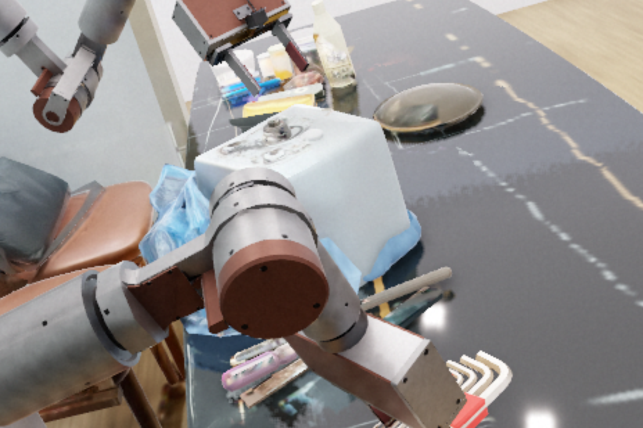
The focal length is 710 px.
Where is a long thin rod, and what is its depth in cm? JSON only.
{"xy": [397, 292], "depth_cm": 90.5}
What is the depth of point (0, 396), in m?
0.469
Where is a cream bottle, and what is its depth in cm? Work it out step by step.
Location: (340, 60)
Edge pixels: (321, 15), (344, 85)
Apparent span = sqrt((344 - 321)^2 + (85 - 15)^2) = 74 px
Actual span ≈ 16.6 cm
Distance from the camera = focal length * actual span / apparent span = 710 * 16.6 / 74 = 159.3 cm
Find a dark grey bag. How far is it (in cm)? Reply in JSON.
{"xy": [9, 218], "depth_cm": 205.2}
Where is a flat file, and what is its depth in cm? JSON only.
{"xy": [262, 394], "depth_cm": 83.8}
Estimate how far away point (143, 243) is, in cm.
100.2
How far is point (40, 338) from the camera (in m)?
0.459
